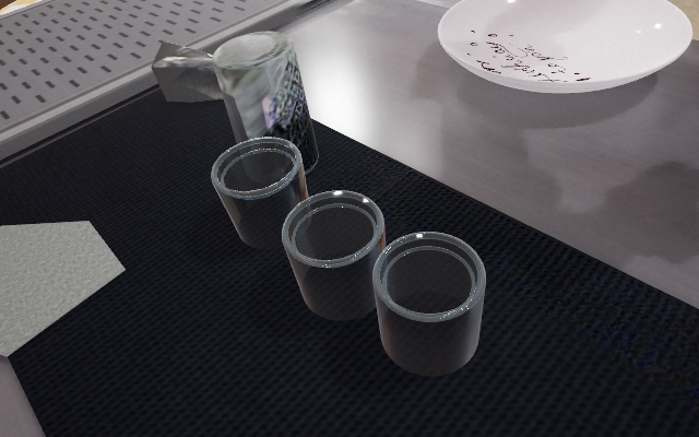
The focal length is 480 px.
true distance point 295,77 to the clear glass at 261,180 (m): 0.126
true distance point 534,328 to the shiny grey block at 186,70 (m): 0.557
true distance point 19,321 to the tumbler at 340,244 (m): 0.327
